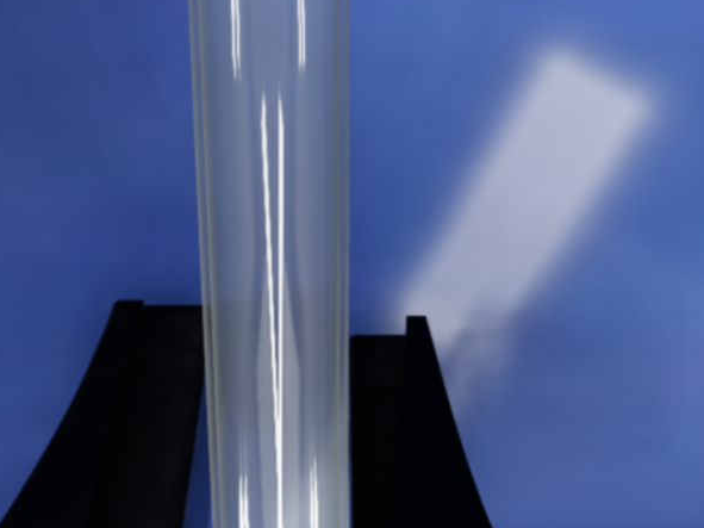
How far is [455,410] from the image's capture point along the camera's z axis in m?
0.161

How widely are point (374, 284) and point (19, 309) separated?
56 millimetres

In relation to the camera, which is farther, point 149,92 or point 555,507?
point 555,507

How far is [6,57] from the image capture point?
14.0 centimetres

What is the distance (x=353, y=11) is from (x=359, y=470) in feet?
0.214

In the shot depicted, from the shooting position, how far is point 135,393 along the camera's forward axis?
0.123 m

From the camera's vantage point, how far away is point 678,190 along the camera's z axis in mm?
149

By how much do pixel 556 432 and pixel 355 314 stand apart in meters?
0.040

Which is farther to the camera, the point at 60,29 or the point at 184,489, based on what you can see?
the point at 60,29

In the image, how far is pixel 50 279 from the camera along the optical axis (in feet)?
0.496

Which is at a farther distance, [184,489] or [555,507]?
[555,507]

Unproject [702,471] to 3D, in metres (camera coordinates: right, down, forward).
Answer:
(0.060, 0.035, 0.166)

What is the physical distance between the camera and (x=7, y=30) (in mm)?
138

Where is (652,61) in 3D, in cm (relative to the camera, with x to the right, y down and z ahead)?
(4.4, -3.0, 14.3)

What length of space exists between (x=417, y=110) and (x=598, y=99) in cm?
2.7

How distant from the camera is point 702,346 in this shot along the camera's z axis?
158mm

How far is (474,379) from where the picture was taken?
0.159 metres
